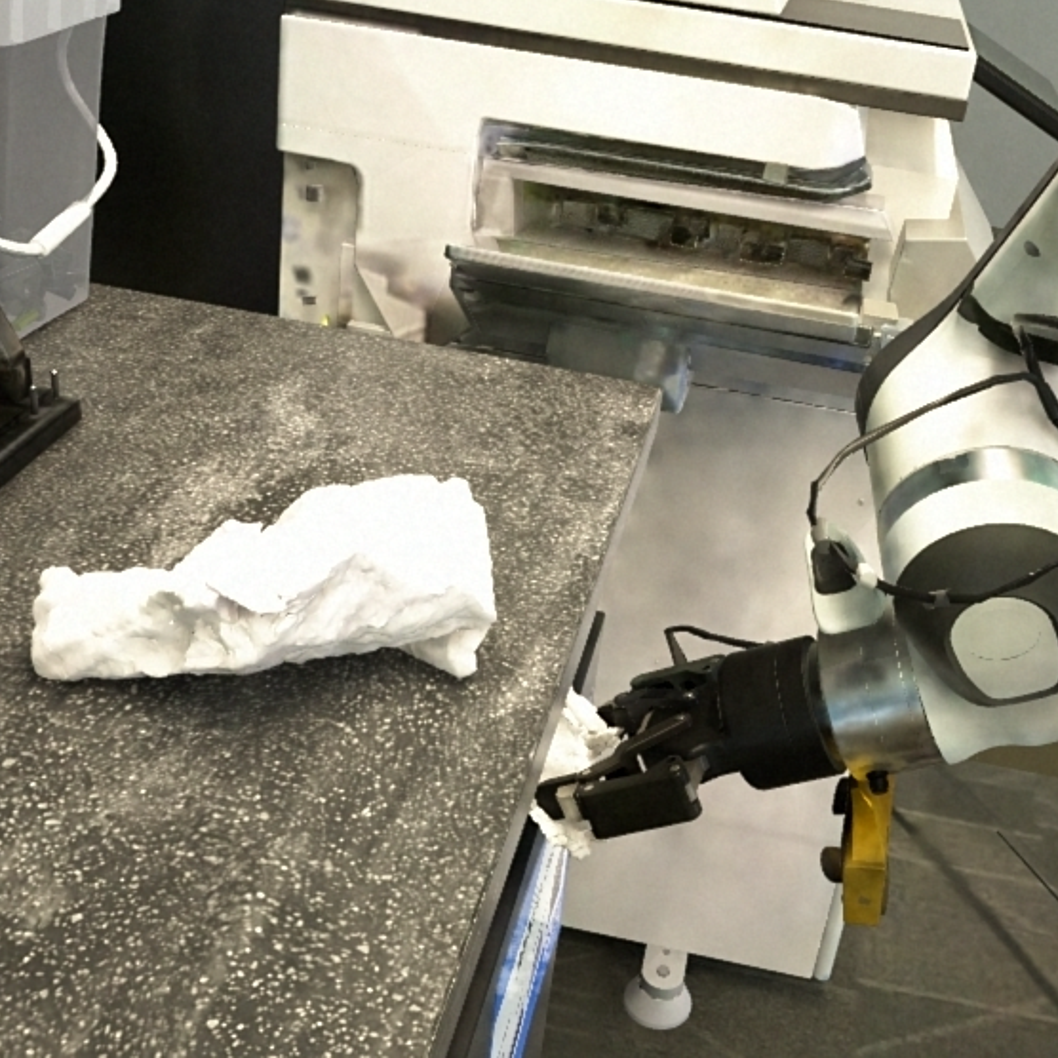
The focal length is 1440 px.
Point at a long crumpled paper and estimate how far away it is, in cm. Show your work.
Location: (337, 600)
Endpoints: (40, 580), (490, 575)
Size in the image = √((490 − 40)² + (580 − 575)²) = 450 px
True size ≈ 19.4 cm
Depth = focal length × true size / size in the image = 1440 × 19.4 / 450 = 62.1 cm
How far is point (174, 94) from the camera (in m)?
1.585
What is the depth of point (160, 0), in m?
1.511
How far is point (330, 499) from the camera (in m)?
0.664
